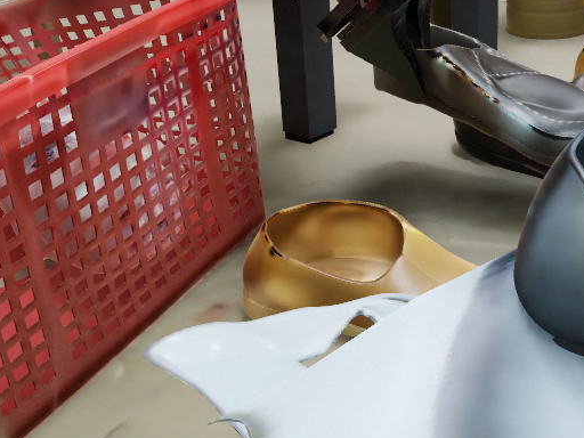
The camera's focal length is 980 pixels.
How much farther the point at [230, 243] is than the point at [81, 244] from the camera: 16.0 cm.
In camera coordinates, the point at [488, 424] has a depth of 33.7 cm.
As for the point at [161, 94] and the point at [326, 120], the farther away is the point at [326, 120].
The z-distance from the camera to the point at [479, 326] is 36.0 cm.
The camera sees the point at [550, 149] at a depth of 73.1 cm.
